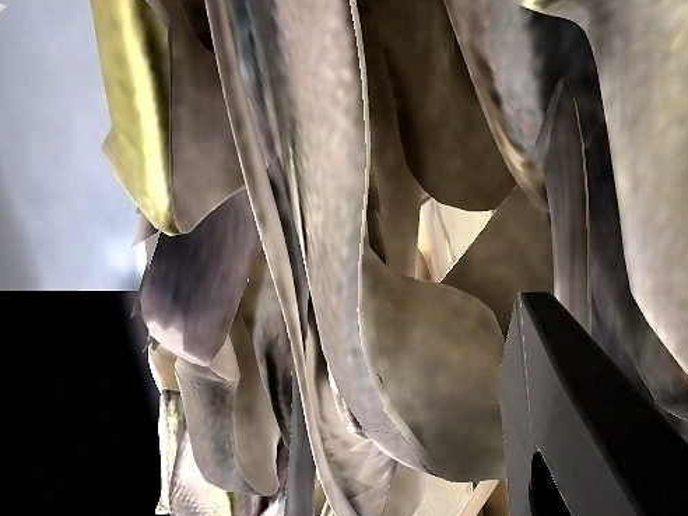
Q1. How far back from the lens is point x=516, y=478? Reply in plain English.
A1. Maybe 114 mm.

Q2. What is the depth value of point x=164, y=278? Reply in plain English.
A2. Close to 265 mm.

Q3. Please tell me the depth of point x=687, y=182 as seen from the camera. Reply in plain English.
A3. 181 mm or so.

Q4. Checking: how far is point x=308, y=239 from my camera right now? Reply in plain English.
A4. Depth: 223 mm.

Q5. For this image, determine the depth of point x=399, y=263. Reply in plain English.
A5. Somewhere near 314 mm.

